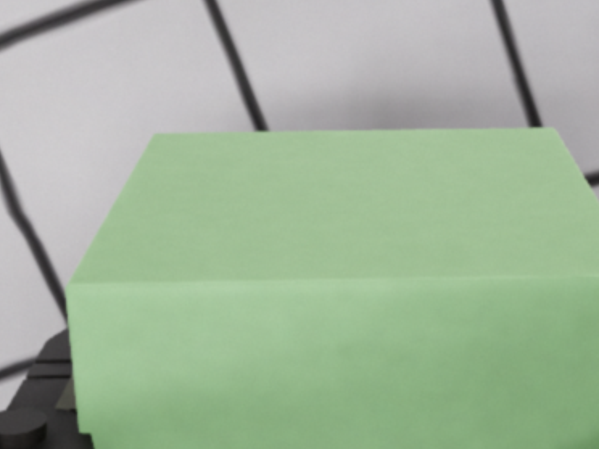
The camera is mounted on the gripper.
How far are pixel [430, 230] and pixel [557, 182] from each other in millimetres?

21

How far is pixel [353, 287] away from pixel [483, 401] in millimetres?

16

Camera distance of pixel [173, 284] in millimetres?

111

How far back from the lens is pixel [144, 201] in millimetres?

133

How far back from the lens is pixel [557, 182] in millimetres?

136

